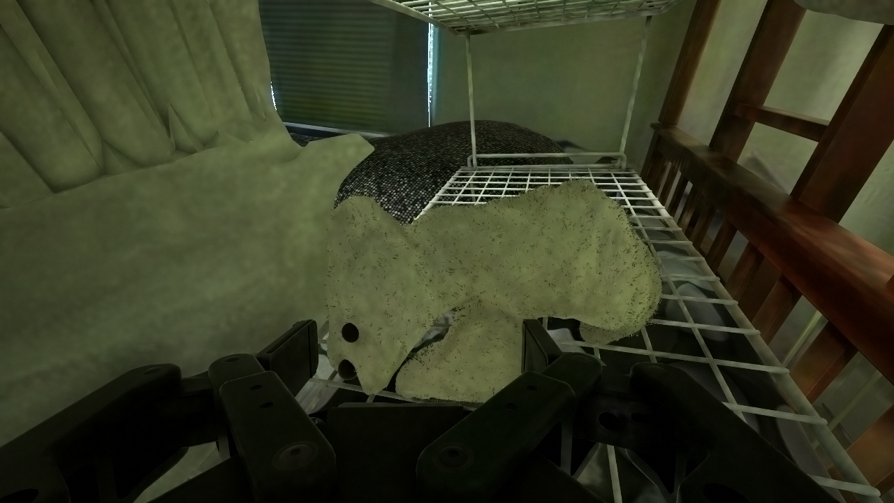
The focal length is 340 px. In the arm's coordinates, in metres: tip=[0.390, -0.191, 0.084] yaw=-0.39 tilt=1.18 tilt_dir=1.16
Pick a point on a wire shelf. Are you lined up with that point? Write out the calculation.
Wire shelf: at (438, 22)
Where the gripper would land if it went straight down: (421, 337)
Error right in the image: about 0.000 m
Error up in the image: about 0.345 m
Image right, in the arm's axes = (cos(yaw), sin(yaw)) = (cos(-0.39), sin(-0.39)) = (0.925, -0.380)
Image up, in the arm's axes = (-sin(yaw), cos(yaw)) = (0.380, 0.925)
Move = error right * image right + error up * image up = 0.000 * (0.925, -0.380) + 0.345 * (0.380, 0.925) = (0.131, 0.319) m
Goal = tip + move = (0.390, -0.191) + (0.131, 0.319) = (0.521, 0.128) m
Distance to move = sqrt(0.131^2 + 0.319^2) = 0.345 m
Lined up (within 0.02 m)? 0.345 >= 0.02, so no
